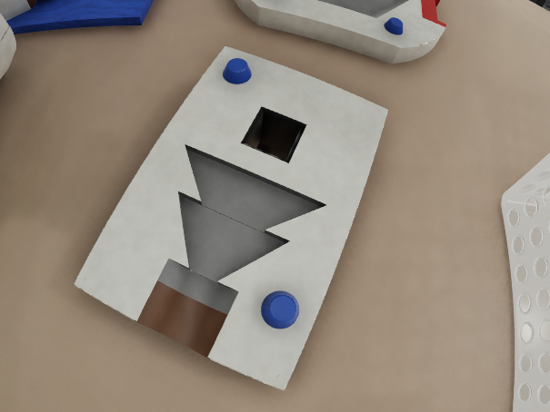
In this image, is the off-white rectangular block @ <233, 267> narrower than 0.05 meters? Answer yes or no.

No.

